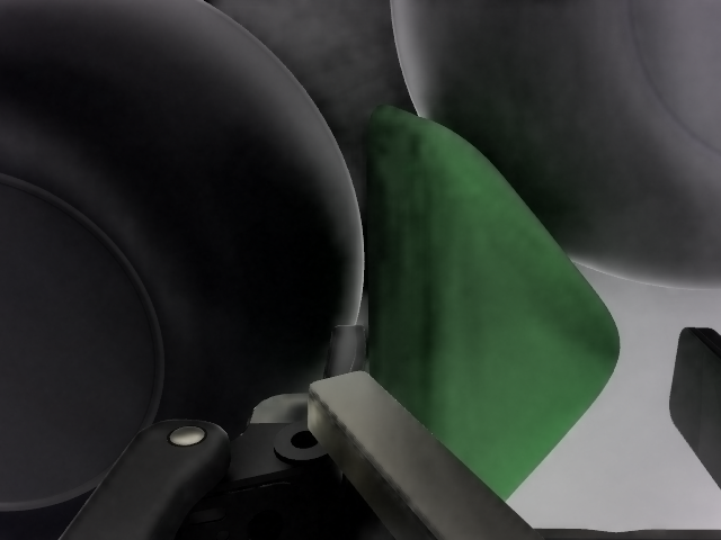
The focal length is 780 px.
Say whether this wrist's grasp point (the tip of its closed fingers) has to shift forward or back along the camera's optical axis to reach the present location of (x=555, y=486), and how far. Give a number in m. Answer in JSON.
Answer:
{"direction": "forward", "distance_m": 0.091}

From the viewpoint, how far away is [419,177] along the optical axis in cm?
15.5

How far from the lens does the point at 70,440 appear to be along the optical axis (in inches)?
7.14

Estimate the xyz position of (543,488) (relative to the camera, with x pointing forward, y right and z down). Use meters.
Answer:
(0.262, 0.062, 0.074)

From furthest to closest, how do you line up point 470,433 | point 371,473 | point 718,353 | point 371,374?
point 371,374
point 470,433
point 718,353
point 371,473

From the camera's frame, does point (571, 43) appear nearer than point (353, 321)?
Yes

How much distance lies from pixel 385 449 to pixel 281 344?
3.64 inches

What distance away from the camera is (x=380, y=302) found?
0.20 metres

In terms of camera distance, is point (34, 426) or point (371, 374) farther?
point (371, 374)

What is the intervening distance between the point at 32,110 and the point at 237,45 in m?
0.06

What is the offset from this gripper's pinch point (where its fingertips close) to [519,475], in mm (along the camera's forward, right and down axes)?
(1, 1, 27)

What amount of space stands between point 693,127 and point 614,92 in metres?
0.02

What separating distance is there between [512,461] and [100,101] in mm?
117

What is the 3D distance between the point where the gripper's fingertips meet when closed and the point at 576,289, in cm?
2.0

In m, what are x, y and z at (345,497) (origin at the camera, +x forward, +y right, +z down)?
(0.119, -0.002, 0.035)

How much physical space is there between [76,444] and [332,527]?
8.7 centimetres

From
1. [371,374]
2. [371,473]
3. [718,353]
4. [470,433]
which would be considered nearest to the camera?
[371,473]

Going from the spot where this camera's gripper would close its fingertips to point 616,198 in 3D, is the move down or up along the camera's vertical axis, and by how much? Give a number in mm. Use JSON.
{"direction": "up", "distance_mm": 34}

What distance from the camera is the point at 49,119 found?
16.1 centimetres

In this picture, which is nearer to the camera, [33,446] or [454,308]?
[454,308]

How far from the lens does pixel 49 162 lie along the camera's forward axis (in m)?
0.16

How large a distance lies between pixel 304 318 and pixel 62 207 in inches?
2.41

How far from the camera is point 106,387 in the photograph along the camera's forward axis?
177 millimetres

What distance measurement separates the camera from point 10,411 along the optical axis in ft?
0.59

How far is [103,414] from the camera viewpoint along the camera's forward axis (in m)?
0.18

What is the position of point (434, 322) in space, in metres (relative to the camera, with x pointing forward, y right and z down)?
(0.159, 0.015, 0.011)

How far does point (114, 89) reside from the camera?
0.546 feet
